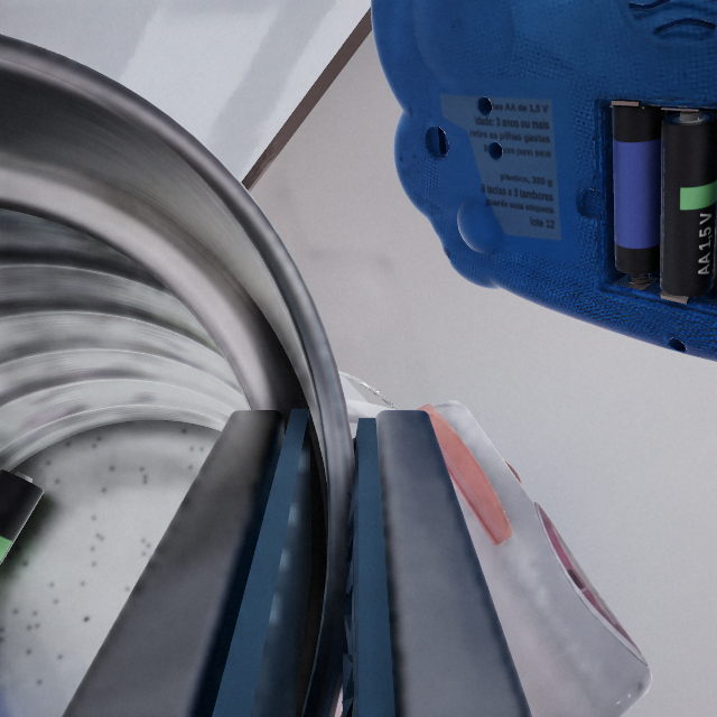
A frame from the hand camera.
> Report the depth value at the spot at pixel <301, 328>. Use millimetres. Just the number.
83
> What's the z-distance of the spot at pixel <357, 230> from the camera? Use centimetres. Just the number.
163.3
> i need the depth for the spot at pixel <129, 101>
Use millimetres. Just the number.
94
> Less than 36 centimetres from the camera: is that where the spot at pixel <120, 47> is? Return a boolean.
false
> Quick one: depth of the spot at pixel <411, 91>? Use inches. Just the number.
10.6
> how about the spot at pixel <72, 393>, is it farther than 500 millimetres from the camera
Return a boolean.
false
